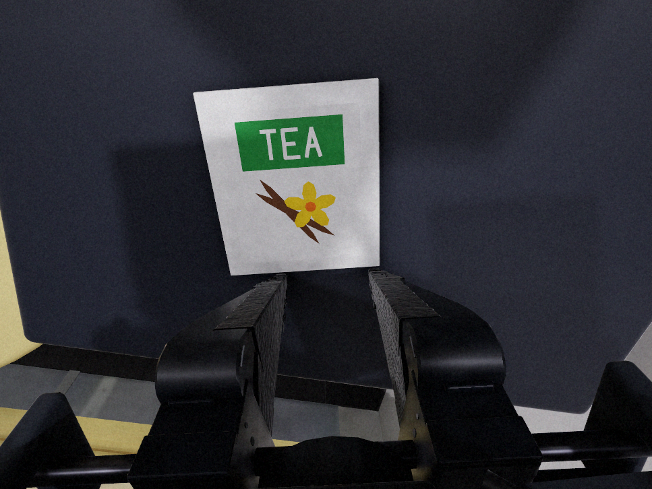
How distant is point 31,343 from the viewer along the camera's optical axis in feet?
1.708

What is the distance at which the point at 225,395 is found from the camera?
8.7cm

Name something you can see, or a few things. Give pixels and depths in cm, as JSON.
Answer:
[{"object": "white sachet", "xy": [298, 211], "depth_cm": 15.8}]

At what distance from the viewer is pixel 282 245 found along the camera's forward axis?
0.165 metres

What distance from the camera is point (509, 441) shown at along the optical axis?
0.243 feet

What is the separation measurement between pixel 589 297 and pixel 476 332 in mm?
133

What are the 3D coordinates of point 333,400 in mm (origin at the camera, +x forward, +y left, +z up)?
(1393, -25, -534)

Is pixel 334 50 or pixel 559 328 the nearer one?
pixel 334 50

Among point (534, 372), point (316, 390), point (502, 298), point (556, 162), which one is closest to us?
point (556, 162)

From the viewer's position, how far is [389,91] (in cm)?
14.3

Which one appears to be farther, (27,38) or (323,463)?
(27,38)

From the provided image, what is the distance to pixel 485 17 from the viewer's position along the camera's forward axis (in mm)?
133

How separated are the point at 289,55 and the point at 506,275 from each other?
12.9 centimetres

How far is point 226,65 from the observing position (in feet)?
0.452

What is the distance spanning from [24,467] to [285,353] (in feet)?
0.404

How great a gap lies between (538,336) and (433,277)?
65 mm

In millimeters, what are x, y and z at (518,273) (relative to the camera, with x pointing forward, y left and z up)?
(181, -85, -13)

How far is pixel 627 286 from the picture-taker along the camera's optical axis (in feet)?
0.609
